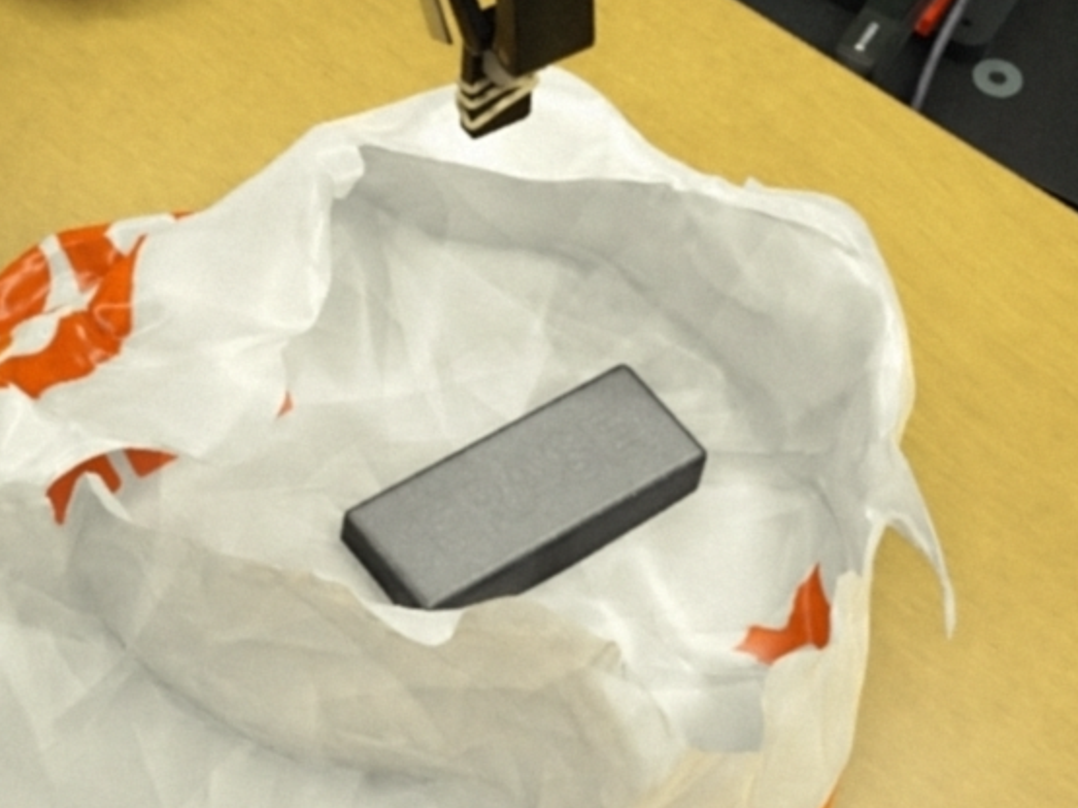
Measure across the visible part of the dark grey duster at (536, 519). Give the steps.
True span ≈ 5.4 cm
Endpoints: (490, 433), (563, 570)
Span in pixels = √((563 - 490)² + (570 - 433)²) = 155 px
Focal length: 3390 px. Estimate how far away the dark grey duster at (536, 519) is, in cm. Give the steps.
Distance from the camera = focal length × true span / span in pixels = 3390 × 5.4 / 155 = 118.1 cm
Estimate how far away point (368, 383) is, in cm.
121.0
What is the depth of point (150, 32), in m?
1.32
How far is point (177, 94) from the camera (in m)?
1.30
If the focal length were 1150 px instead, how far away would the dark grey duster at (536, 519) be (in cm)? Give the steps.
Distance from the camera = focal length × true span / span in pixels = 1150 × 5.4 / 155 = 40.1 cm
